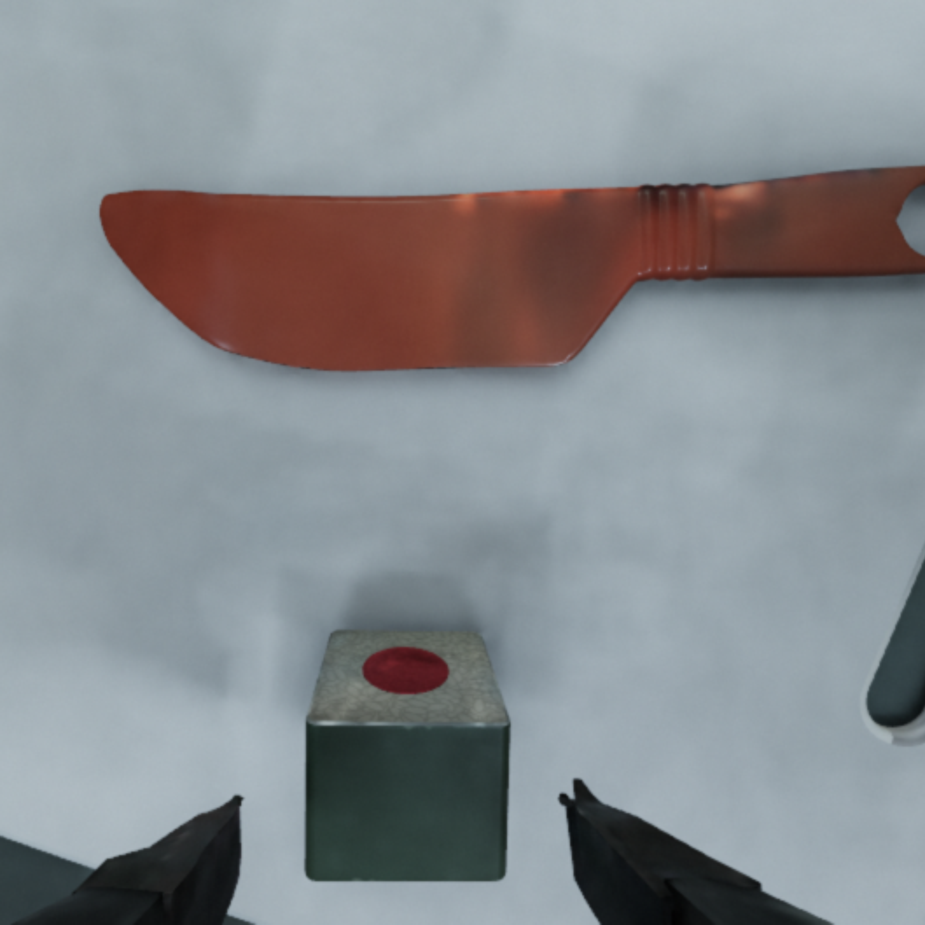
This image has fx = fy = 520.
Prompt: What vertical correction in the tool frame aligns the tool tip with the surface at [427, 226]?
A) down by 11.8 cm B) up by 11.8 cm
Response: B

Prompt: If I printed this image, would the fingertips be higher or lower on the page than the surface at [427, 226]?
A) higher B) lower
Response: B

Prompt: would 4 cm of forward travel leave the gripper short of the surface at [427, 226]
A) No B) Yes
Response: A

